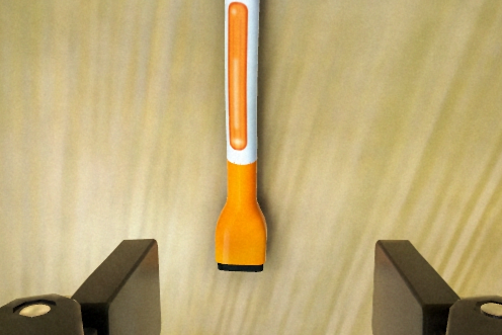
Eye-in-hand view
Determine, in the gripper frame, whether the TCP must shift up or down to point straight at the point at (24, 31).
up
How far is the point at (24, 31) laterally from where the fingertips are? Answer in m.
0.077 m to the left
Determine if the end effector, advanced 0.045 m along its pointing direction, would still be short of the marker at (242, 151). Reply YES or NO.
YES
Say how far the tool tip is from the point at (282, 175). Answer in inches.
3.4 in
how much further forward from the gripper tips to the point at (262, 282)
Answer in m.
0.102 m
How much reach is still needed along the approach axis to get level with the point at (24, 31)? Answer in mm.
73 mm
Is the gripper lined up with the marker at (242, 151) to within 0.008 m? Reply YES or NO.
NO
